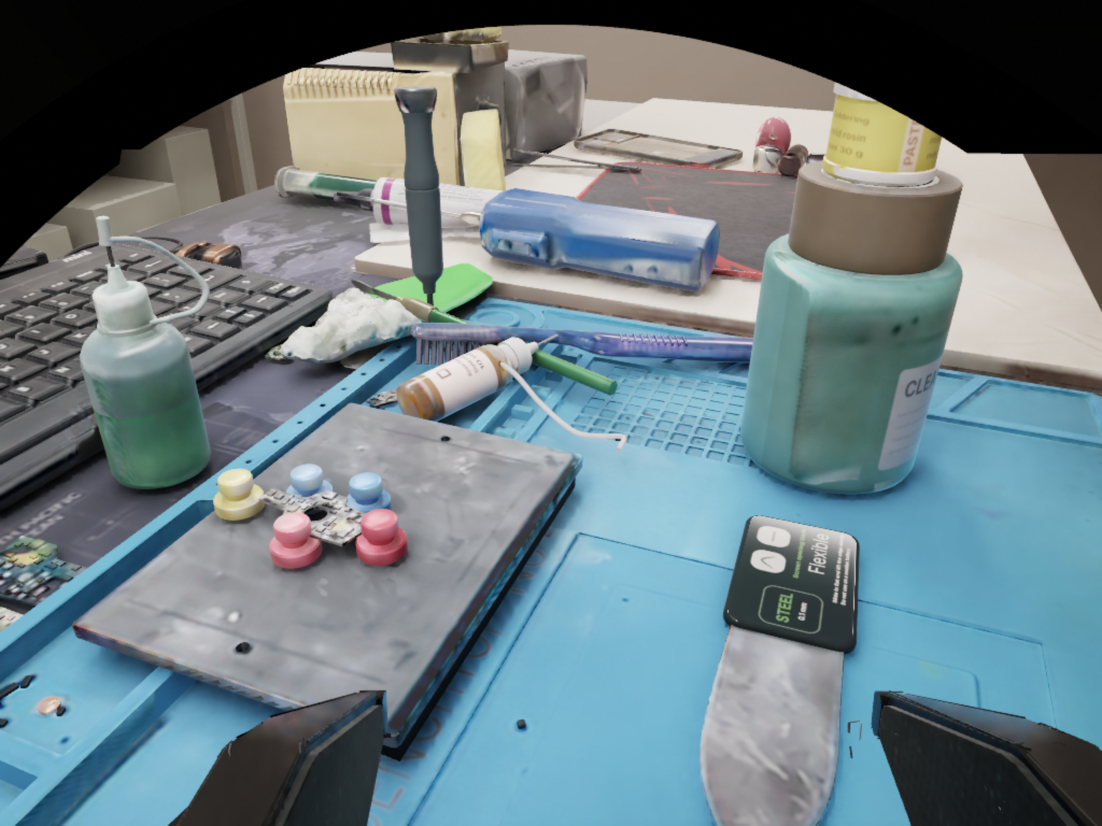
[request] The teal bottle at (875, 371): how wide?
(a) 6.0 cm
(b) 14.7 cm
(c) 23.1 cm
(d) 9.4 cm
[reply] a
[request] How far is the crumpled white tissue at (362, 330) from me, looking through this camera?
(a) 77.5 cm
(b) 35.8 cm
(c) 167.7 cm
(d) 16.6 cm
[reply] b
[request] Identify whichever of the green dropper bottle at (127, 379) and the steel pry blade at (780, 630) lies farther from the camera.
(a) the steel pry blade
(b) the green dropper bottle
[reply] b
